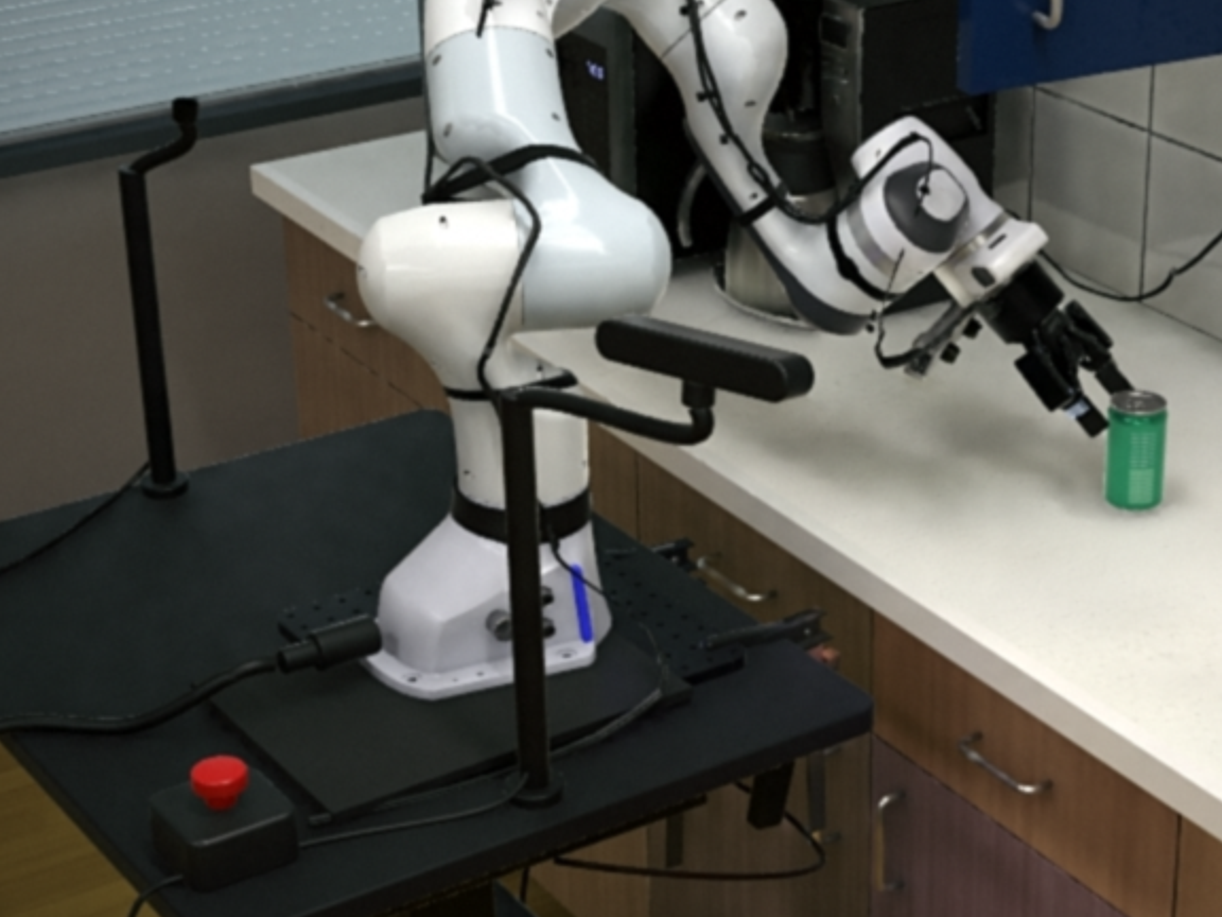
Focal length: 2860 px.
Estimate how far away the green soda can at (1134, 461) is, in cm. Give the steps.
Actual size ≈ 11.5 cm
Edges: (1132, 511), (1139, 390)
Size in the image = √((1139 - 1132)² + (511 - 390)²) = 121 px
Depth = focal length × actual size / size in the image = 2860 × 11.5 / 121 = 271.8 cm
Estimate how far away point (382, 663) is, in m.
2.408
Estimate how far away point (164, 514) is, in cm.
272.5
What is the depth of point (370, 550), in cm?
265.5
